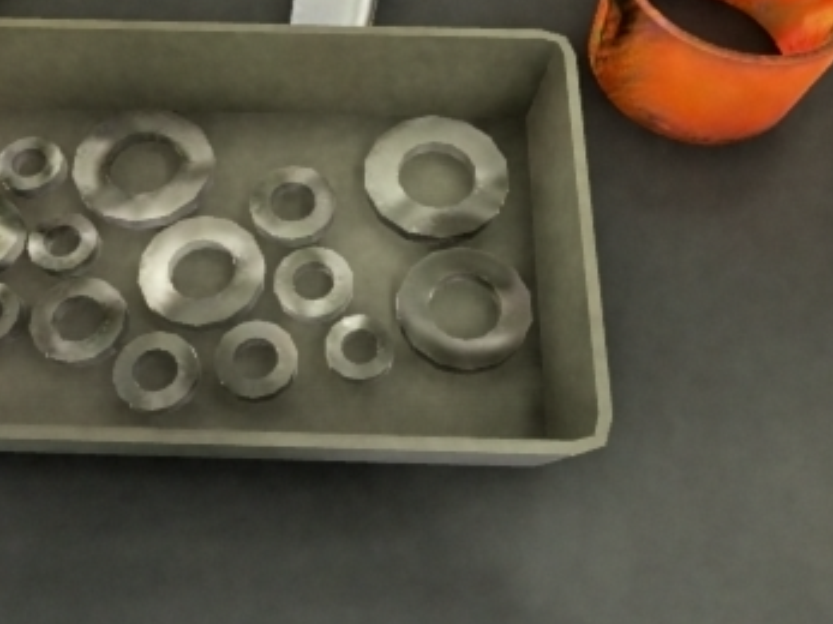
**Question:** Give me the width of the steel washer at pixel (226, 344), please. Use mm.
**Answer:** 14 millimeters

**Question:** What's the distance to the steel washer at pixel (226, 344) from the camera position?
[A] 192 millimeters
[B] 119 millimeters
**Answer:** [B] 119 millimeters

